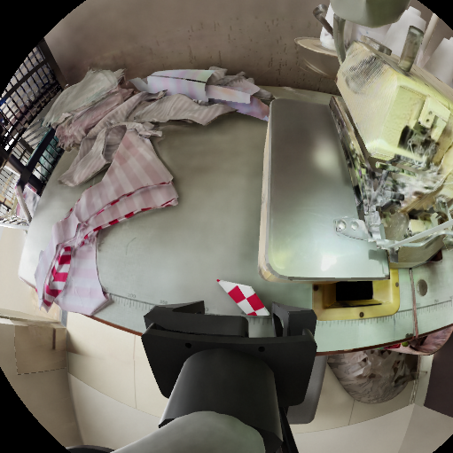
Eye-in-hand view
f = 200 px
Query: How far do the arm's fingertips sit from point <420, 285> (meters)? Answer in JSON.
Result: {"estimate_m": 0.268}
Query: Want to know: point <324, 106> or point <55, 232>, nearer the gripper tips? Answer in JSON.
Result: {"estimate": "point <324, 106>"}
